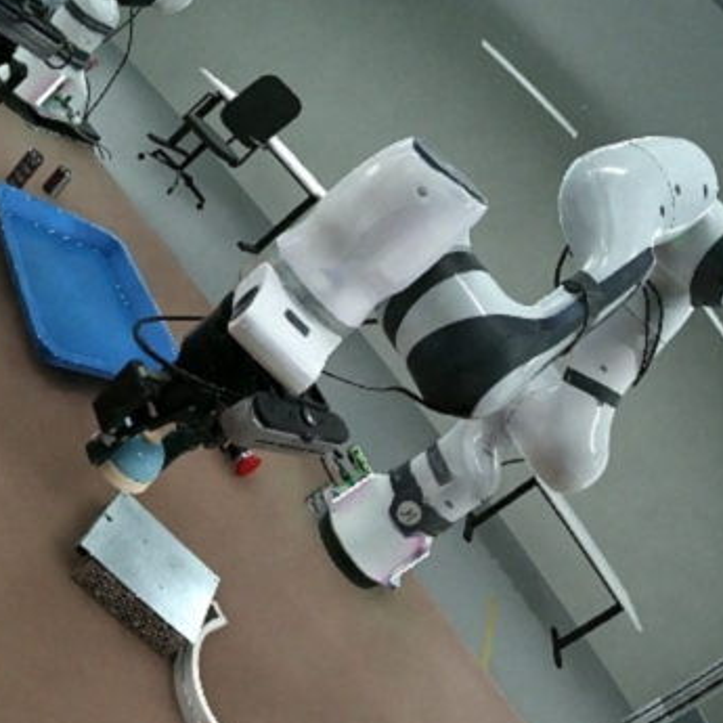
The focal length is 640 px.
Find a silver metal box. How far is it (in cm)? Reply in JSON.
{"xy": [141, 545], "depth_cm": 55.0}
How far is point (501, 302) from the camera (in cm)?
44.8
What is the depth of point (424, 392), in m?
0.468
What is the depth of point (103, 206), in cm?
106.8
